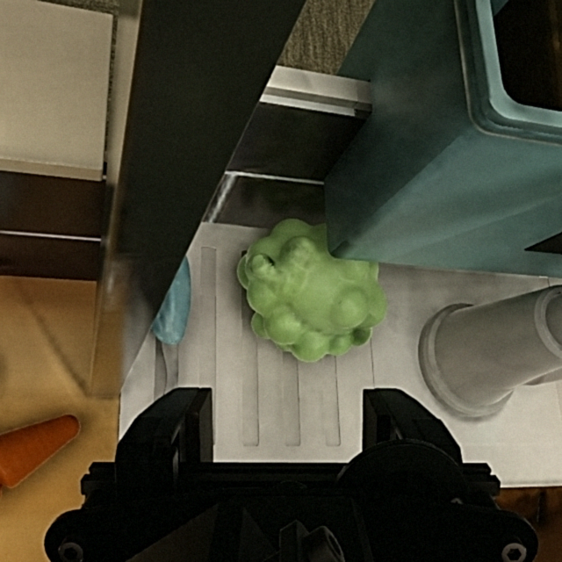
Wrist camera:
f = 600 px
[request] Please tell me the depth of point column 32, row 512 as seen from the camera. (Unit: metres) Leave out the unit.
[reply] 0.210
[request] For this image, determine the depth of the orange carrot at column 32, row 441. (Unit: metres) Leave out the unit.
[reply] 0.202
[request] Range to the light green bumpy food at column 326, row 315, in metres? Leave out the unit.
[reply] 0.228
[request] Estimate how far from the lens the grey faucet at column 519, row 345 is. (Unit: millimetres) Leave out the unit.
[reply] 227
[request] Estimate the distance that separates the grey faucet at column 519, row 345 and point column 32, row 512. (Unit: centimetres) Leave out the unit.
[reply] 18.6
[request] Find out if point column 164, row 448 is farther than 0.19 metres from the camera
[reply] no
